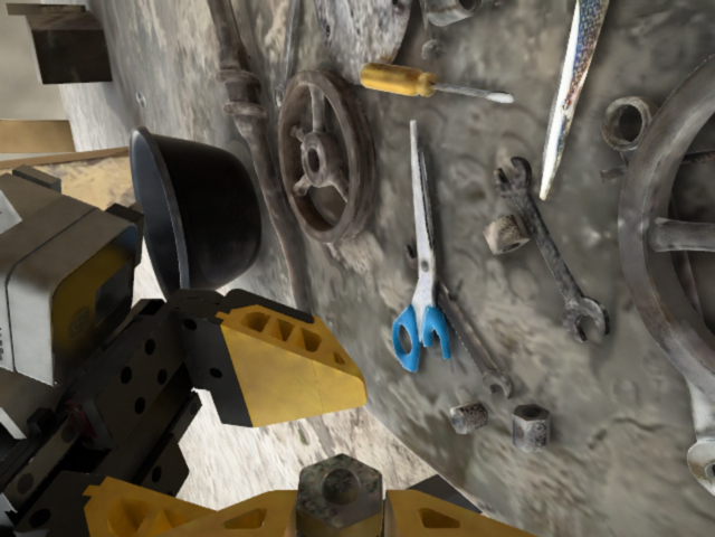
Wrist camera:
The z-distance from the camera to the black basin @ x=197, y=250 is 0.615 metres.
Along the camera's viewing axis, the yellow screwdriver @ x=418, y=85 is 0.345 metres out.
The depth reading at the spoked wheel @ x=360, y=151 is 0.433 metres.
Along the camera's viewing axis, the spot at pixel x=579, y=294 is 0.287 metres out.
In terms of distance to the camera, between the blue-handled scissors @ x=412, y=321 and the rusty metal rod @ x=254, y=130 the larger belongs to the rusty metal rod.
